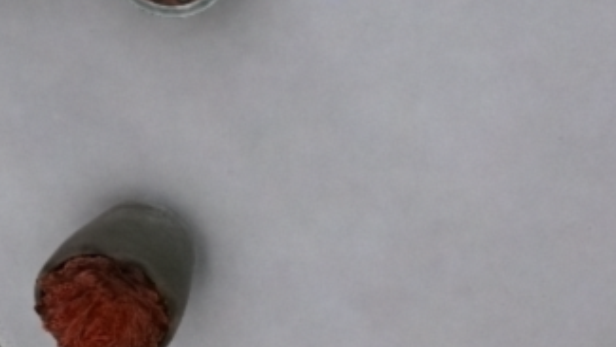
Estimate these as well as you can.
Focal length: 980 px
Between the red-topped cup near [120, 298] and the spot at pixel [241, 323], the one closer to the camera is the red-topped cup near [120, 298].
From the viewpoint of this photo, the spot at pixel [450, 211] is 436 mm away.
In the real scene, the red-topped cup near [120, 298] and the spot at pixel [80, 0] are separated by 123 mm, point to point.
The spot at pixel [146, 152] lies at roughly 448 mm from the camera.
